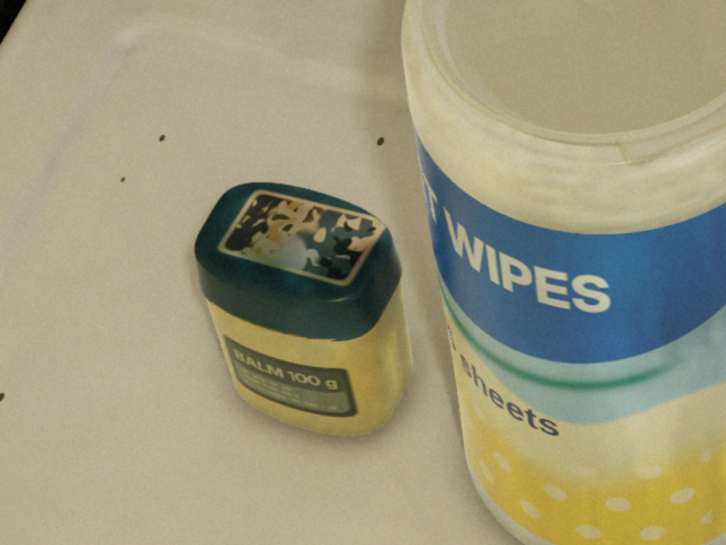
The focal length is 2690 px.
Seen from the camera, the small tub near (265, 363) lies at a depth of 34 inches.
The camera depth at the surface at (662, 480) is 31 inches.
The camera sees the surface at (511, 304) at a depth of 29 inches.
From the camera's viewpoint, the farther of the surface at (341, 394) and the surface at (170, 34) is the surface at (170, 34).
